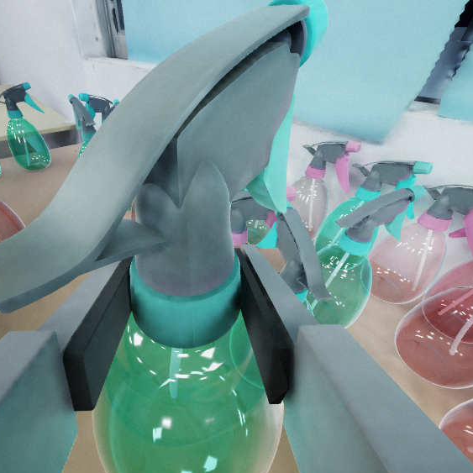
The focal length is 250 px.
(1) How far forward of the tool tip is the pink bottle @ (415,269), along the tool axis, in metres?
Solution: 0.207 metres
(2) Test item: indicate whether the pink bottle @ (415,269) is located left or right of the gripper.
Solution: right
